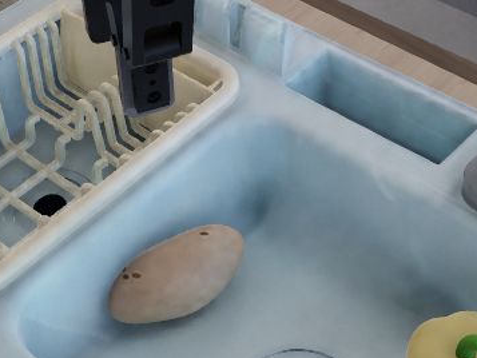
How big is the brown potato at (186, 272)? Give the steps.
True size ≈ 7.1 cm
Endpoints: (108, 308), (244, 246)
Size in the image = √((244 - 108)² + (308 - 246)²) = 149 px
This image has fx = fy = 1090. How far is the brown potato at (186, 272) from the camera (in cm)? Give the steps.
Distance = focal length × true size / size in the image = 1090 × 7.1 / 149 = 51.9 cm
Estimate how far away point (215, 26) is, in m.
0.58
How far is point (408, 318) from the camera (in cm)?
51.1
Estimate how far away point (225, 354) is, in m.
0.50
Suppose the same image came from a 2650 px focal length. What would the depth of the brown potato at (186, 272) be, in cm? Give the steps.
Distance = focal length × true size / size in the image = 2650 × 7.1 / 149 = 126.3 cm
